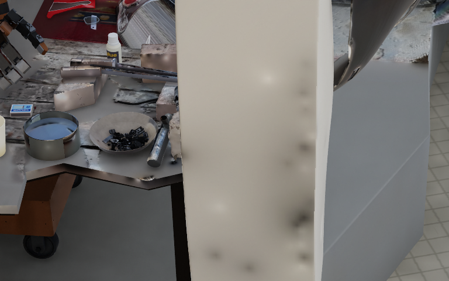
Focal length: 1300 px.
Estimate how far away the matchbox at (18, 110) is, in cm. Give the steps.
Real size ~ 7.0 cm
Edge pixels: (10, 110), (33, 110)
Size in pixels = 33 - 10 = 23 px
Distance from the camera = focal length * real size / size in pixels = 1300 * 7.0 / 23 = 395.7 cm
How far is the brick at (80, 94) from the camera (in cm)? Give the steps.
Real size ~ 9.4 cm
Edge pixels: (79, 77), (82, 107)
Size in pixels = sqrt((82 - 79)**2 + (107 - 77)**2) = 30 px
Distance from the camera = focal length * real size / size in pixels = 1300 * 9.4 / 30 = 407.3 cm
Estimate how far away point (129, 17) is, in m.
4.37
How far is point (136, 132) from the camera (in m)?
3.92
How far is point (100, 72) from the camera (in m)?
4.06
